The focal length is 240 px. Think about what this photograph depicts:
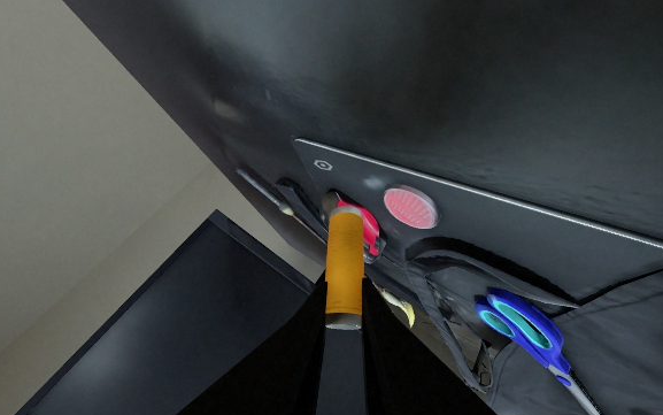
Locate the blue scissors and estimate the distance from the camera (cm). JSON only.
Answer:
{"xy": [548, 344], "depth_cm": 22.0}

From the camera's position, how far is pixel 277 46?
6.93 inches

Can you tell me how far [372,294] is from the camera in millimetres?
86

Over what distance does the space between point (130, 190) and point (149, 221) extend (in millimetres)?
191

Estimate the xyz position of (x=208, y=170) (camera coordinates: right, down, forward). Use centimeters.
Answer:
(-73.8, -21.9, 149.6)

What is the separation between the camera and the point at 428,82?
12.8 cm

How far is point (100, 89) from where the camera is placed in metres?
1.071

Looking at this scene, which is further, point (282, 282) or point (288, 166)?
point (282, 282)

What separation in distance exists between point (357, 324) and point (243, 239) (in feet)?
1.032

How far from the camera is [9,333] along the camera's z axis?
112.0 centimetres

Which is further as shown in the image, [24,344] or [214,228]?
[24,344]

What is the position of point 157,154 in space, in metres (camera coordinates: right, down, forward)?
(-0.908, -0.275, 1.313)

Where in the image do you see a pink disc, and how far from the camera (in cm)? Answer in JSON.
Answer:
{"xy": [415, 204], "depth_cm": 20.1}

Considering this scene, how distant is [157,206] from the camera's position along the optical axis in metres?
1.400

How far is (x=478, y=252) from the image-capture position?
21.0cm

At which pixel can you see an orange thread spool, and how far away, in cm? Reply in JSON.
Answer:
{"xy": [342, 250], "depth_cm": 11.3}

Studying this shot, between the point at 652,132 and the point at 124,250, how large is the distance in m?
1.705

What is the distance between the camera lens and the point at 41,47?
0.923m

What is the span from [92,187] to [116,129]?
0.294m

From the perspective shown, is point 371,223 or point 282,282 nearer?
point 371,223
